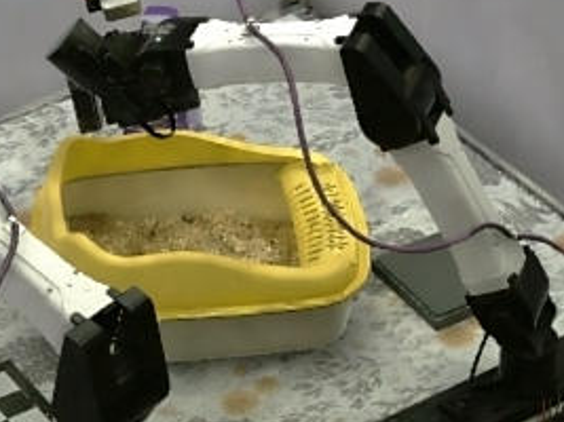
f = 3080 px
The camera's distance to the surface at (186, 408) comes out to 3.30 metres.
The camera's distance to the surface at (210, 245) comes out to 3.53 metres.
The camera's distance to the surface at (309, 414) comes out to 3.30 metres.
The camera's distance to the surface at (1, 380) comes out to 3.31 metres.
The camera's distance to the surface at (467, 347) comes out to 3.39 metres.
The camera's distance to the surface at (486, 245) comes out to 3.20 metres.
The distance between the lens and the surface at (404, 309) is 3.44 metres.
